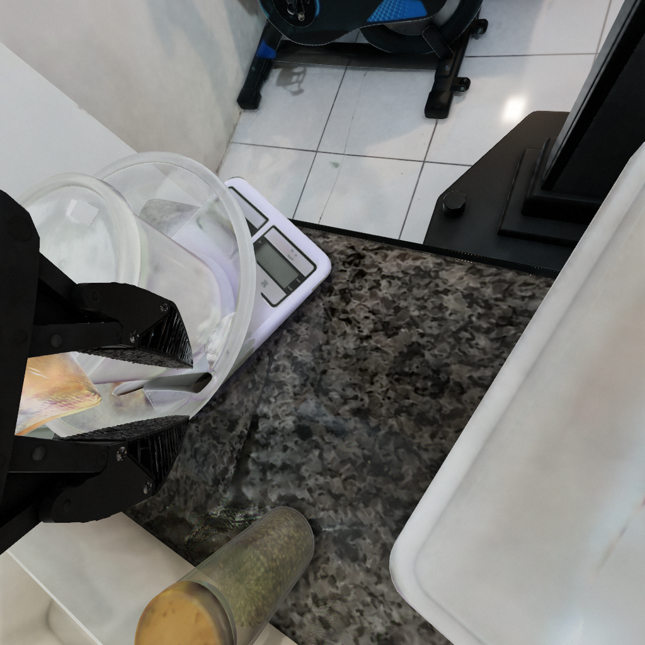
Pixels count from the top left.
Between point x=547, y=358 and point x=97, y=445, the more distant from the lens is point x=547, y=358.
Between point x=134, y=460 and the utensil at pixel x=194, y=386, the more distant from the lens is the utensil at pixel x=194, y=386.
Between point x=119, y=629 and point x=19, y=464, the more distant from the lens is point x=119, y=629.
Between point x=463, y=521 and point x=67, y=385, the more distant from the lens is point x=463, y=521.
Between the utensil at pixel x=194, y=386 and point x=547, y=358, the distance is 0.215 meters.
